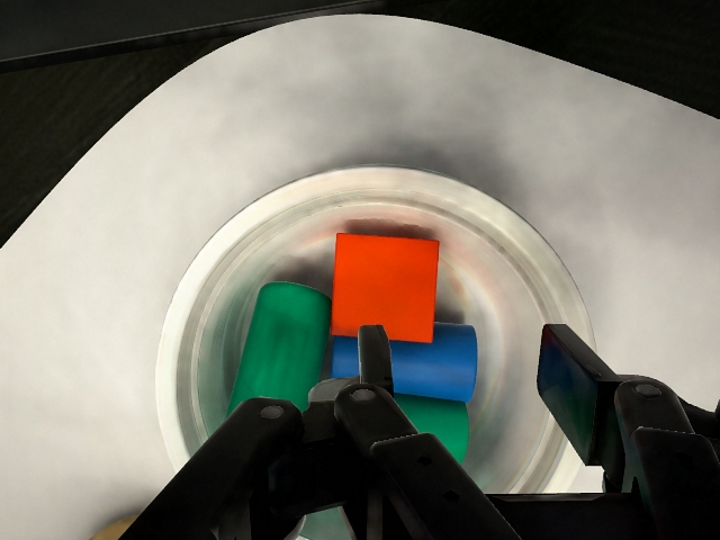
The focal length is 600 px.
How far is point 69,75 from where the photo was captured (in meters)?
1.015

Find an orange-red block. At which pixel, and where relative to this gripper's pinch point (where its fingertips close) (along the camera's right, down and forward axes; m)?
(372, 275), offset (-0.024, -0.022, 0.059)

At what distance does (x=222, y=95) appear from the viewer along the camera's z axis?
257 millimetres

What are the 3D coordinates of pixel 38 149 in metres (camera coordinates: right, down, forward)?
(-0.551, -0.208, 1.030)

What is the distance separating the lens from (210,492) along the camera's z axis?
9.4 centimetres

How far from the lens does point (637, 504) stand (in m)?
0.097

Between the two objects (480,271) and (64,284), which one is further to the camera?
(64,284)

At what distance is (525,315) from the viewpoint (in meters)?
0.227

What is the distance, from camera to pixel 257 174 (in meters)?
0.261

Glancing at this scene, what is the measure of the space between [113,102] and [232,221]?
939 mm

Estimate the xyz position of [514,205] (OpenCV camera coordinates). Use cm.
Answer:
(6.7, -2.8, 26.1)

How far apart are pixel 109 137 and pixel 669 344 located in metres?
0.263

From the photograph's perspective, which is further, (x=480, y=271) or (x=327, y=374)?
(x=327, y=374)

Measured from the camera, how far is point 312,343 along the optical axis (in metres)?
0.229

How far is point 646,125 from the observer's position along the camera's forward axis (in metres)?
0.256

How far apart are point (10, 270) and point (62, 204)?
3.9 cm

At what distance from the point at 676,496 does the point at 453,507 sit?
0.033 m
